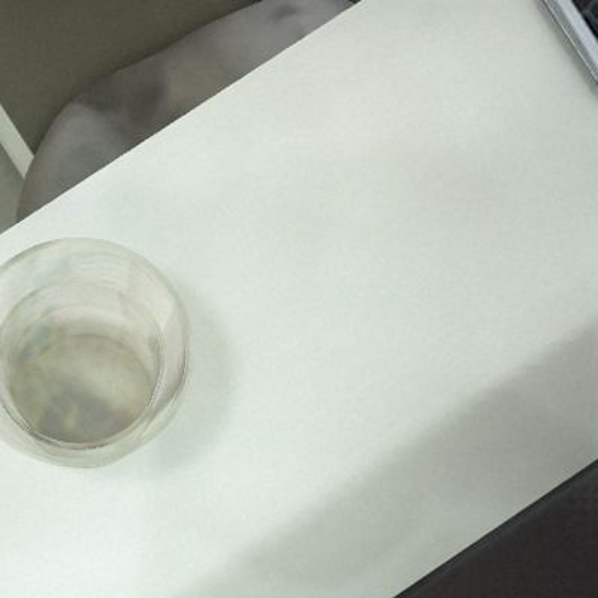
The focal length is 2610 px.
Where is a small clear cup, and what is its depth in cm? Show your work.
Location: (71, 378)
Edges: (18, 425), (141, 302)
Apparent span = √((141 − 18)² + (425 − 302)²) = 174 px
Actual span ≈ 5.6 cm
Depth = focal length × actual span / apparent span = 2610 × 5.6 / 174 = 84.0 cm
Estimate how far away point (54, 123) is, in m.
1.095
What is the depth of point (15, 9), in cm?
111.1
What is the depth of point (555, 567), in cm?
82.7
